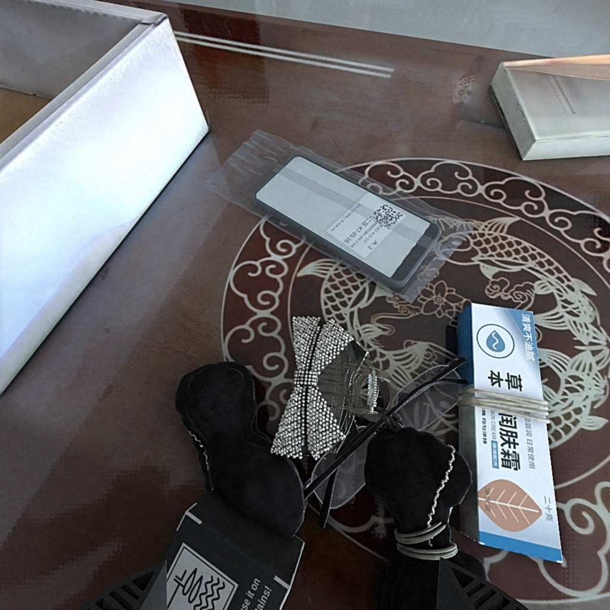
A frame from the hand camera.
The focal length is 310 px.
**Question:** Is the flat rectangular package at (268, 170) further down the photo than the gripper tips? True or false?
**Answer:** False.

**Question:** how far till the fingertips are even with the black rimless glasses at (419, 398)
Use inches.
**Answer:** 4.6 inches.

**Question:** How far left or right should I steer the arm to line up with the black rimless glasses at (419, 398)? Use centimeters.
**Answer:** Right: 8.0 centimeters.

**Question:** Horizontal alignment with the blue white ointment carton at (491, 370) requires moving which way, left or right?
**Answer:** Right.

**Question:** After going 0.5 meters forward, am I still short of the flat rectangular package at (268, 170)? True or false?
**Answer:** False.

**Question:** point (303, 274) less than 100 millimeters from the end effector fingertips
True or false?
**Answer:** False.

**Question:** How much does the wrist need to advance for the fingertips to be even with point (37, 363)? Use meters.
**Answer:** 0.153 meters.

